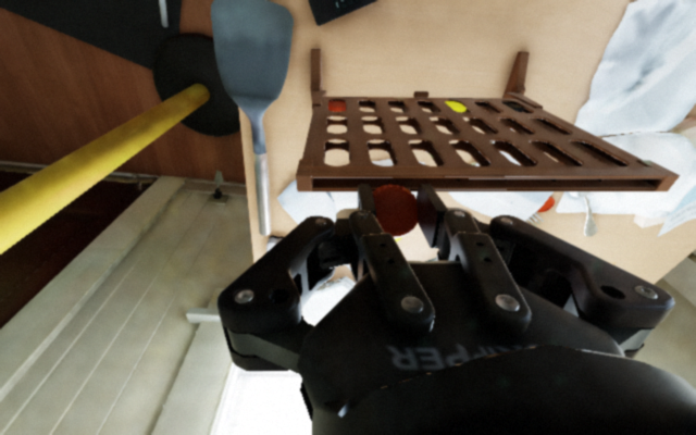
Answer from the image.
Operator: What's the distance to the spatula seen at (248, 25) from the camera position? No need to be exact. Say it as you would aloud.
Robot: Thirty-three centimetres.
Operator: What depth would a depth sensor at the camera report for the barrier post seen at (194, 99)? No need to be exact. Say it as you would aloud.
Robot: Ninety-one centimetres.
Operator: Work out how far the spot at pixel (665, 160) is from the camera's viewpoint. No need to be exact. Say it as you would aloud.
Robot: Forty-one centimetres.
